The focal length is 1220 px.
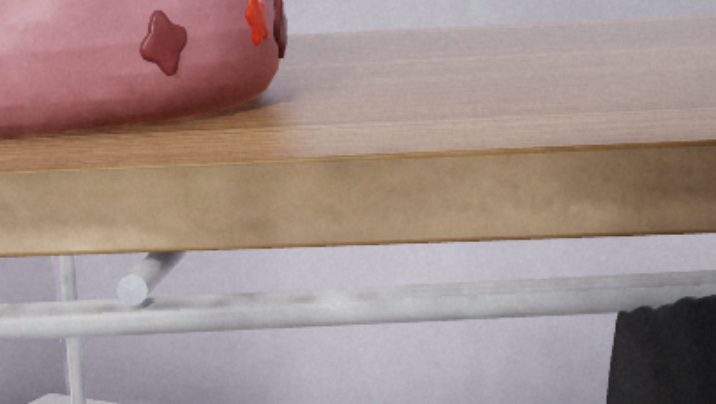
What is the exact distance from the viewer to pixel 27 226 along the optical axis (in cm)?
12.9

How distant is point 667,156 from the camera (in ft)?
0.401

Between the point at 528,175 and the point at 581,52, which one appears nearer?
the point at 528,175

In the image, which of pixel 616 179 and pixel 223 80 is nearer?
pixel 616 179

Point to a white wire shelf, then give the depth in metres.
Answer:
(427,175), 0.125 metres

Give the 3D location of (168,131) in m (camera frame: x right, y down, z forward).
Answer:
(-0.023, -0.009, 0.149)

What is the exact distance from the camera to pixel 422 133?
5.36 inches

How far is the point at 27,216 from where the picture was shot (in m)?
0.129

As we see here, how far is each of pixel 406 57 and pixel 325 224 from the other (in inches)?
4.20

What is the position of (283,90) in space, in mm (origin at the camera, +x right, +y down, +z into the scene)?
(-11, -17, 185)

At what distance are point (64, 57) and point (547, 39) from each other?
0.419 ft

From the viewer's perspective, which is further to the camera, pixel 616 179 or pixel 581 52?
pixel 581 52

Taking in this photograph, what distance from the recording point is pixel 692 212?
4.85 inches

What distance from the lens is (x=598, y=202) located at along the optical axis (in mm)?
124

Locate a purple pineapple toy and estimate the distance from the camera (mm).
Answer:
[18, 4], 145 mm

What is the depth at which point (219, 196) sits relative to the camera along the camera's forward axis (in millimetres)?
127

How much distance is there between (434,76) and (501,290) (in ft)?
0.255

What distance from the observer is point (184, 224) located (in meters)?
0.127

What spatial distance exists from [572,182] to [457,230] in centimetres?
1.2
